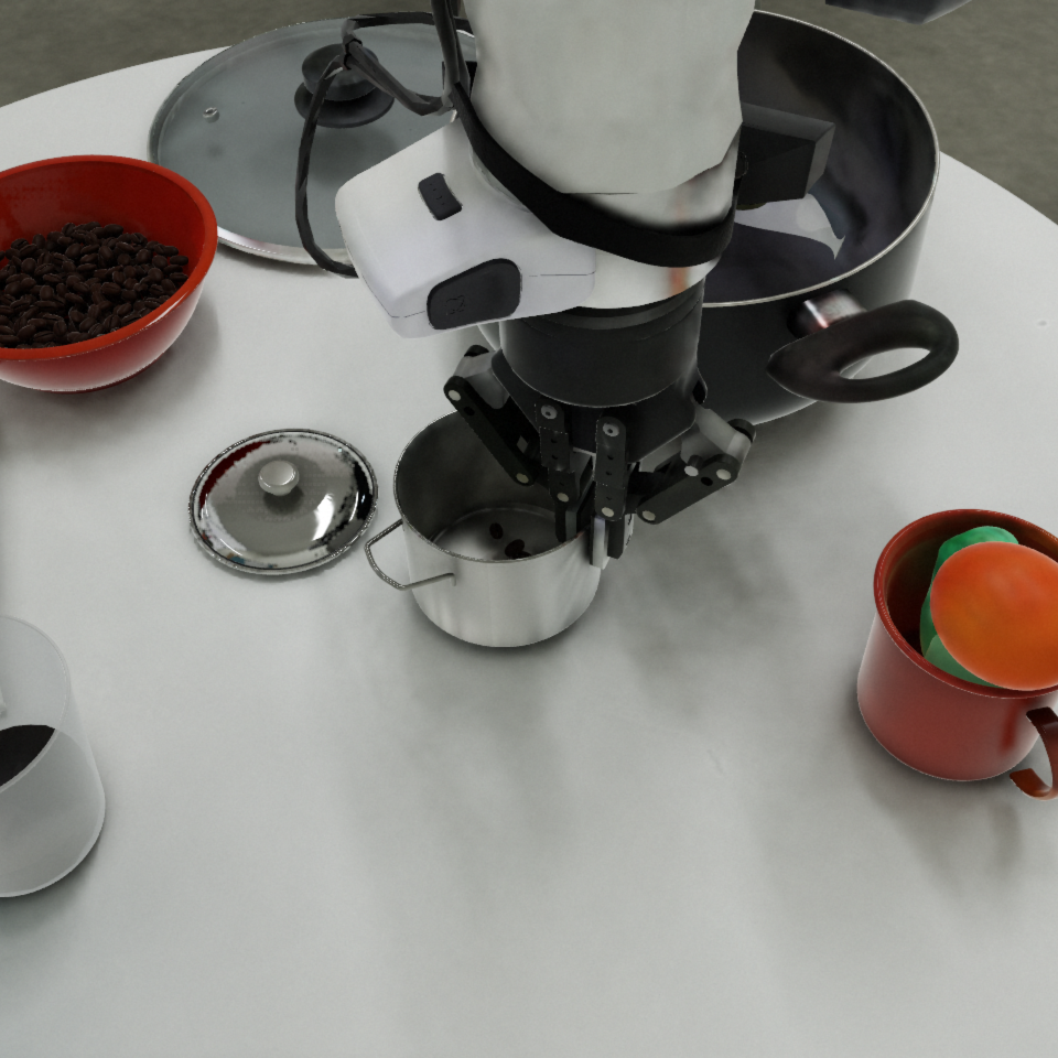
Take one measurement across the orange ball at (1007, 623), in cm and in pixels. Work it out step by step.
True span ~ 5.2 cm
Opposite edges: (980, 678), (1043, 554)
Span in pixels = sqrt((1043 - 980)**2 + (678 - 554)**2) = 139 px
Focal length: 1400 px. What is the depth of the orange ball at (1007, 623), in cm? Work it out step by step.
Depth = focal length * true span / span in pixels = 1400 * 5.2 / 139 = 52.4 cm
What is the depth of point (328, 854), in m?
0.574
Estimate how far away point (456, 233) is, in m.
0.437
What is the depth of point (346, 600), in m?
0.654
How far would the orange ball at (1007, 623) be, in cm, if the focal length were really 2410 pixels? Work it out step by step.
Depth = focal length * true span / span in pixels = 2410 * 5.2 / 139 = 90.2 cm
